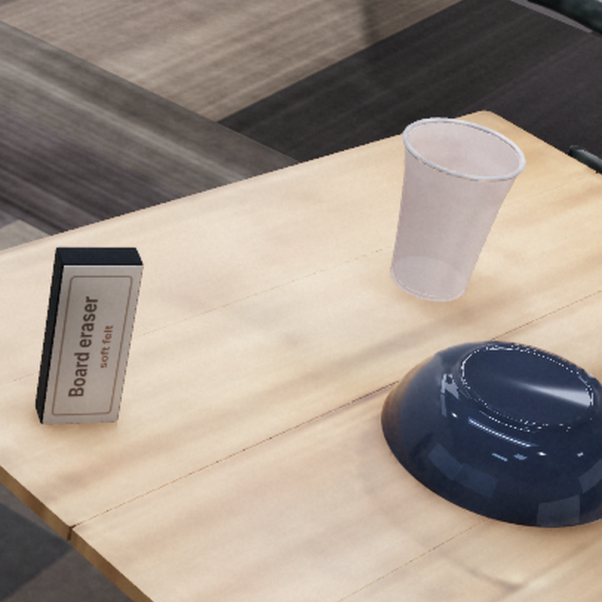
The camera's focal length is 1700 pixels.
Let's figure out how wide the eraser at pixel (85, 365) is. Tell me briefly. Somewhere near 0.2 ft.
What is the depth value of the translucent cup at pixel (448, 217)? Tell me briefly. Estimated at 4.6 ft.
